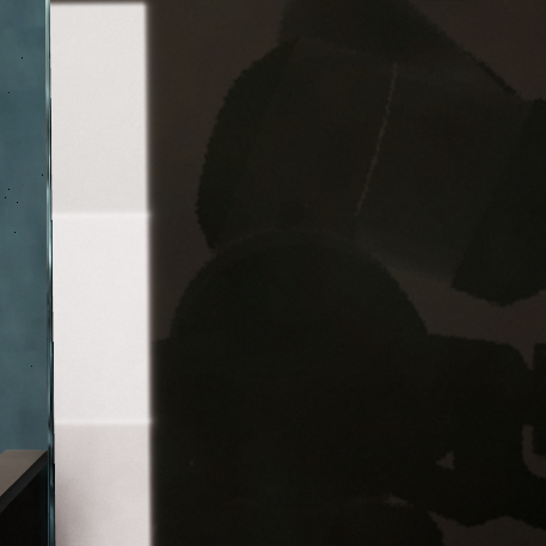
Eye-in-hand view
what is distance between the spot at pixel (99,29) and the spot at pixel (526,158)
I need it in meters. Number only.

0.050

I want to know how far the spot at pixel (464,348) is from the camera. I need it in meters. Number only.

0.077

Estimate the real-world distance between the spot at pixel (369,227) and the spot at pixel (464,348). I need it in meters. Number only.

0.017

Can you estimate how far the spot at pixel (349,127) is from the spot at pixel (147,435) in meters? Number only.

0.042

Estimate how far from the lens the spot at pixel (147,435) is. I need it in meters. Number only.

0.077

